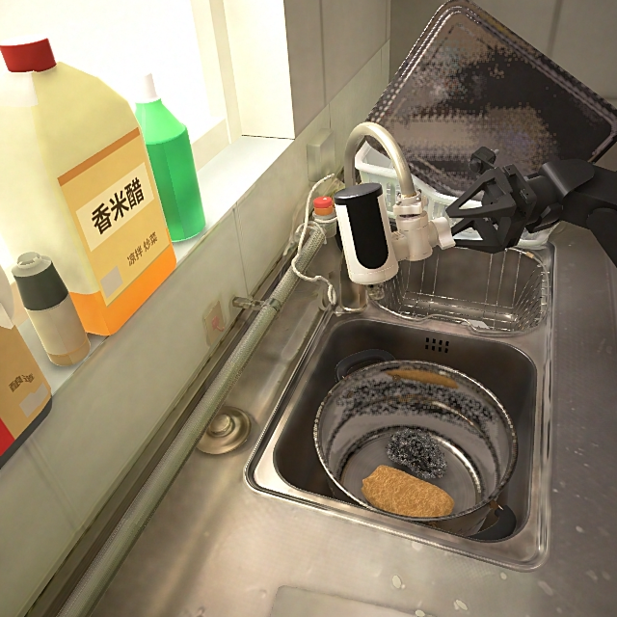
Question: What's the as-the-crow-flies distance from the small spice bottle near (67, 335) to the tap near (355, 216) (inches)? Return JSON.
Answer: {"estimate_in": 14.0}

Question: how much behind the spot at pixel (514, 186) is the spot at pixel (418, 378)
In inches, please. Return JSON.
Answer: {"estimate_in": 9.0}

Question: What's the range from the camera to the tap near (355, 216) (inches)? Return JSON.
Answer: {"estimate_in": 26.6}

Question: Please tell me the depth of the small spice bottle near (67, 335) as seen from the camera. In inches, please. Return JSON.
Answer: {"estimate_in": 21.4}

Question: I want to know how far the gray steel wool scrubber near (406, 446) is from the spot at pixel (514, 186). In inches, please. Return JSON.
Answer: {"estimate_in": 18.2}

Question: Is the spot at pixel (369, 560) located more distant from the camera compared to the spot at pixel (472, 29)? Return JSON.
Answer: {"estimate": false}

